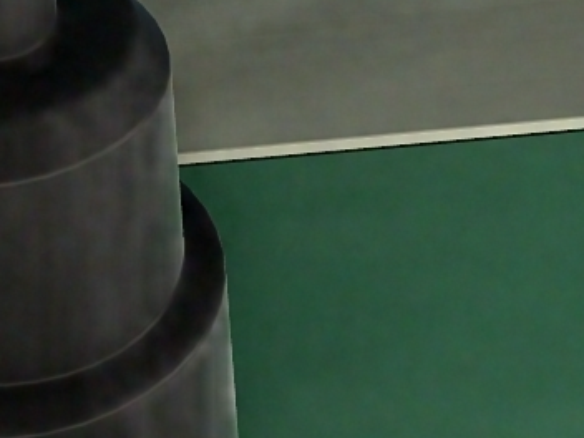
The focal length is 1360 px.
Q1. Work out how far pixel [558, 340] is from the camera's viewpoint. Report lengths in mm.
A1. About 124 millimeters from the camera.

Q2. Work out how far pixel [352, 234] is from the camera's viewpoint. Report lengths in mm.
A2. About 113 millimeters from the camera.

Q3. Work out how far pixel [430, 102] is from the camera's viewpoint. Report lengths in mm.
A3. About 109 millimeters from the camera.

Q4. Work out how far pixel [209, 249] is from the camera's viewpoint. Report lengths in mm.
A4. About 89 millimeters from the camera.

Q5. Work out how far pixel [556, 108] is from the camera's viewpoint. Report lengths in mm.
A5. About 107 millimeters from the camera.

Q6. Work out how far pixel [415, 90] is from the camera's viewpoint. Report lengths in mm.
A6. About 110 millimeters from the camera.

